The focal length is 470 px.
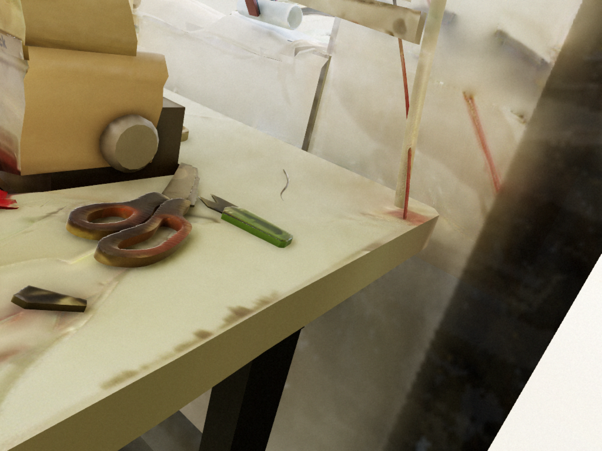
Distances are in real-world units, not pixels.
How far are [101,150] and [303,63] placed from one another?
0.385 meters

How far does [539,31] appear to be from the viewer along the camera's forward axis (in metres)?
0.538

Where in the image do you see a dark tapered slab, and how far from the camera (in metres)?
(32, 295), 0.270 metres

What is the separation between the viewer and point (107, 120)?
43.6 centimetres

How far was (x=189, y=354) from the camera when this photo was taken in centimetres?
27.0

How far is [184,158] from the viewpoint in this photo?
557mm

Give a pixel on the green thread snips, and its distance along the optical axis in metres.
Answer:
(248, 218), 0.429 metres

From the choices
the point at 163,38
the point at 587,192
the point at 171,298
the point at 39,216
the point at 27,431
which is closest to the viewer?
the point at 27,431

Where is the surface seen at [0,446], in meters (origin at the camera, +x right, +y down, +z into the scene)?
(-0.124, 0.091, 0.192)

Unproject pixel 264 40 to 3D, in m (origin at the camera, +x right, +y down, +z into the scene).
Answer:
(-0.060, -0.301, 0.763)

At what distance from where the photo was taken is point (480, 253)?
0.630 metres

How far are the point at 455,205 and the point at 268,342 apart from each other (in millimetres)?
389

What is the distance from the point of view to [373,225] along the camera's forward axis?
1.629 ft

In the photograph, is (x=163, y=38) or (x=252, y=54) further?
(x=163, y=38)

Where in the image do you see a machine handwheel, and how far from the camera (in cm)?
(130,134), 44.4 cm

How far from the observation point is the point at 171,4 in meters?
0.861

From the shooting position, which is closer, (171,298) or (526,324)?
(171,298)

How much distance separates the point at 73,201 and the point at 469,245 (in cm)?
48.8

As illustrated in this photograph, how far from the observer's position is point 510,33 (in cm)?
55.7

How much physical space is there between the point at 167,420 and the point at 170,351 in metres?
0.959
